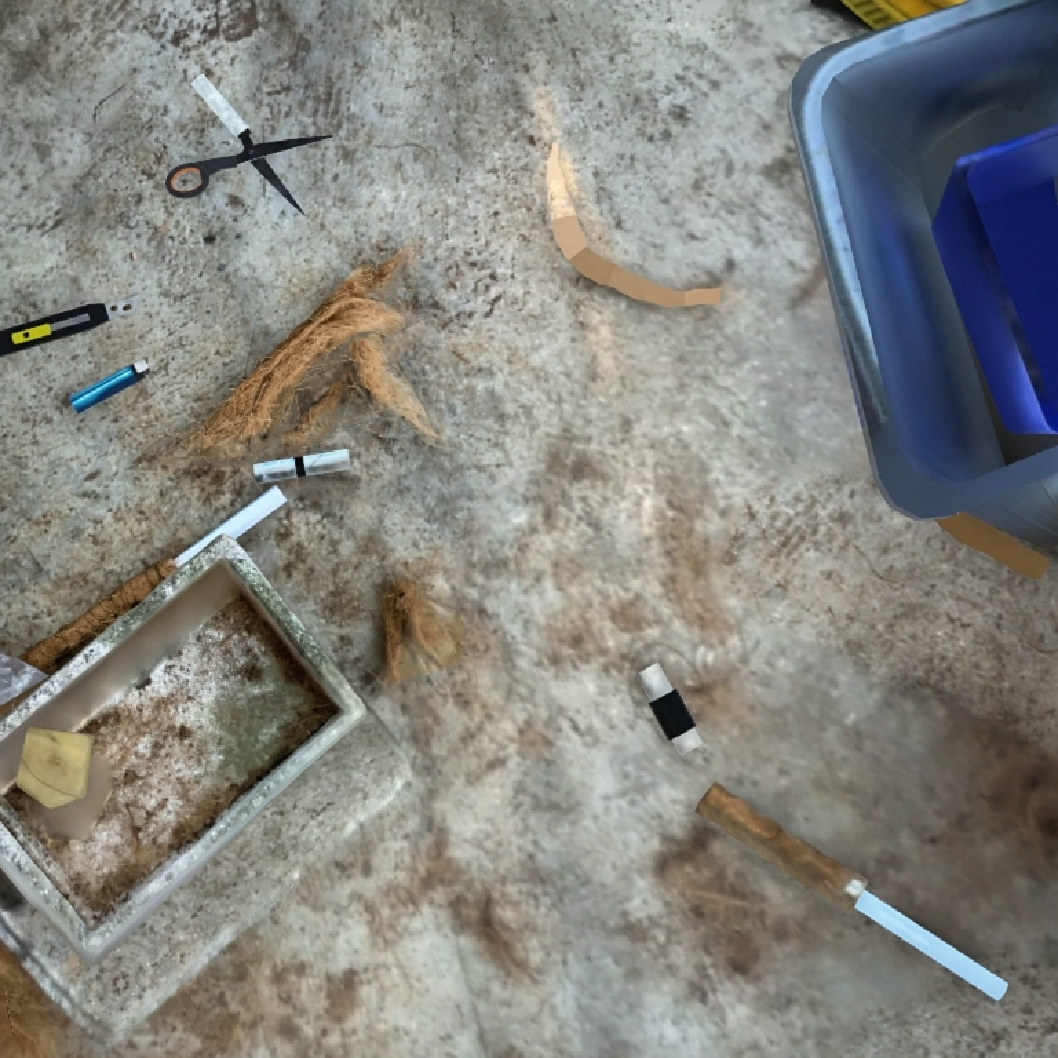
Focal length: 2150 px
### How far should the jaws open to grab the yellow sponge seen at (48, 750)?
The width across the yellow sponge seen at (48, 750) works out to 0.06m.

### How much distance lies between the black banded white cylinder seen at (674, 730) and the rectangular trough seen at (161, 792), point to point?
Between the black banded white cylinder seen at (674, 730) and the rectangular trough seen at (161, 792), the distance is 0.48m.

### Work out how far the curved tan strip seen at (664, 295) is from the camera's viewpoint.
As far as I can tell, the curved tan strip seen at (664, 295) is 2.06m from the camera.

### Checking: how far is the brown white rod seen at (747, 820) from the curved tan strip seen at (664, 295)?
The straight-line distance between the brown white rod seen at (747, 820) and the curved tan strip seen at (664, 295) is 0.50m.

